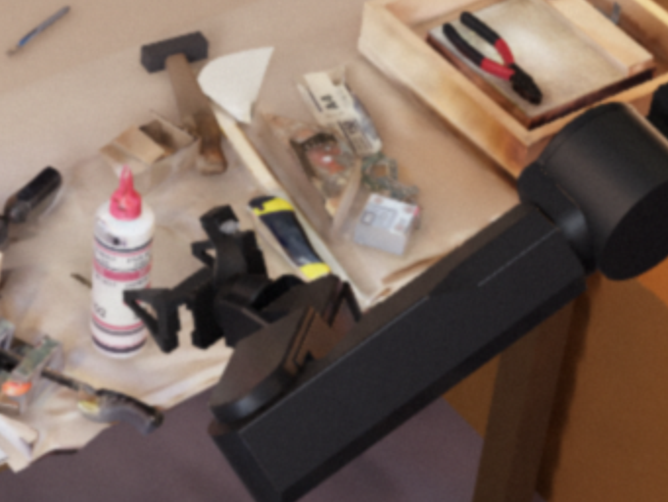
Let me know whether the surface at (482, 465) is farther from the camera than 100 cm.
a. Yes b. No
a. Yes
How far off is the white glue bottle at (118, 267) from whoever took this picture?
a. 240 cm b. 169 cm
a. 240 cm
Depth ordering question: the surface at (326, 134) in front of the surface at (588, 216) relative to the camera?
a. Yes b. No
b. No
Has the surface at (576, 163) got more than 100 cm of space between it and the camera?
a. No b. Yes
b. Yes
